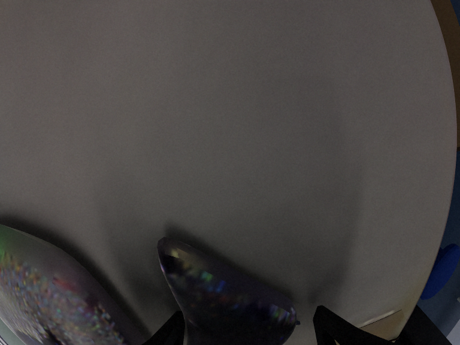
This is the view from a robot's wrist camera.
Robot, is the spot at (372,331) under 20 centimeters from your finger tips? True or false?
True.
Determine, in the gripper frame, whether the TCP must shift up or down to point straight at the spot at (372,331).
To aim directly at the spot at (372,331), the end effector must shift, in its own frame, down.
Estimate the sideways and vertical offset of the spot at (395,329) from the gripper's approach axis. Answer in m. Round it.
Move the gripper 0.17 meters right and 0.09 meters down.
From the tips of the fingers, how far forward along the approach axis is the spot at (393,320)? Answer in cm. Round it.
~1 centimeter.
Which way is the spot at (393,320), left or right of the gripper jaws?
Right.
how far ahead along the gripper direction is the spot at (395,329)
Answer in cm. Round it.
~1 centimeter.
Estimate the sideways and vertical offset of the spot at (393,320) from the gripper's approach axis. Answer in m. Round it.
To line the gripper up with the spot at (393,320) in its own frame, it should move 0.15 meters right and 0.07 meters down.
